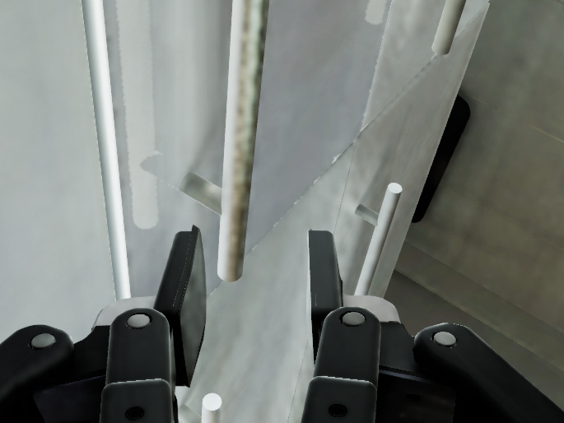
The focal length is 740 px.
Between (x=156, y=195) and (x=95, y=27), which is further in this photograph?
(x=156, y=195)

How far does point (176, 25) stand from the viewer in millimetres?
257

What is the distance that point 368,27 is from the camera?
0.429 m

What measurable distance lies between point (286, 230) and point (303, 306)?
166mm

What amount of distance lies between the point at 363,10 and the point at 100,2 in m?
0.220

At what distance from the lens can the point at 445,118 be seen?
2.478 ft

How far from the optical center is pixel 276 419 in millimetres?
808

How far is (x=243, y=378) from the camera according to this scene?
23.62 inches

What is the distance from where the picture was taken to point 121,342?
14.6 cm

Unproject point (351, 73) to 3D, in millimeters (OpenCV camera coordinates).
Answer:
(42, -83, 444)

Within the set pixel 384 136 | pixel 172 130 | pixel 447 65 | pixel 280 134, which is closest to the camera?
pixel 172 130

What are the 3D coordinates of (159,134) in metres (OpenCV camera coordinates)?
(-0.047, -0.030, 0.284)

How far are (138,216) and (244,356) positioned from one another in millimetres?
290

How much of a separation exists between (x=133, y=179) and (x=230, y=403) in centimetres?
36.3

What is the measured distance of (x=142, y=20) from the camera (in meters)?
0.239

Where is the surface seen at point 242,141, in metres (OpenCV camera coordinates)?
(-0.015, -0.027, 0.278)

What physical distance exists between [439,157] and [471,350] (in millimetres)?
1115

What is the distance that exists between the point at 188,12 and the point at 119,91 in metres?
0.039

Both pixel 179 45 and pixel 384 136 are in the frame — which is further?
pixel 384 136

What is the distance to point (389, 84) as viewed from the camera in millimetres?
527

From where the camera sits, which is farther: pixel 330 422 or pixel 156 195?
pixel 156 195

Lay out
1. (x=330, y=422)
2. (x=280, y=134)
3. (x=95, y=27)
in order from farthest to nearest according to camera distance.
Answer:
(x=280, y=134), (x=95, y=27), (x=330, y=422)

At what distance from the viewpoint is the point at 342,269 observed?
0.712m
